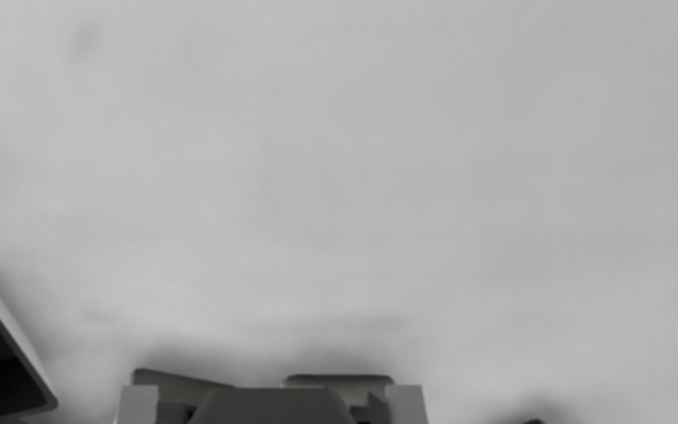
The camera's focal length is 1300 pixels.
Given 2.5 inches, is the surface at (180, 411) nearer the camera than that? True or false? False
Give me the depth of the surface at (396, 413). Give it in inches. 5.1 inches
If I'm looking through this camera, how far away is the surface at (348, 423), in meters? 0.125 meters
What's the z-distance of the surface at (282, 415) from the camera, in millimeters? 125 millimeters
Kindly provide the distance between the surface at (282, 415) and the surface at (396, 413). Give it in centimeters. 1.2 centimeters
